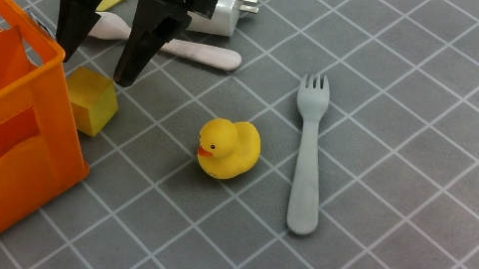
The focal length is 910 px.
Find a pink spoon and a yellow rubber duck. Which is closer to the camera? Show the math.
Pink spoon: at (212, 58), depth ≈ 76.3 cm
Yellow rubber duck: at (227, 143), depth ≈ 66.0 cm
Comparison: 66.0 < 76.3
Closer: yellow rubber duck
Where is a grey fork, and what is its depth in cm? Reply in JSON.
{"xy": [308, 191], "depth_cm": 66.3}
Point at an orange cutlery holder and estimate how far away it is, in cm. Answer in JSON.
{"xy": [28, 118], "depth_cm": 71.7}
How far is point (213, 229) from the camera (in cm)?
65.6
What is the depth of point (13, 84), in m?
0.592
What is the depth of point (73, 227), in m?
0.670
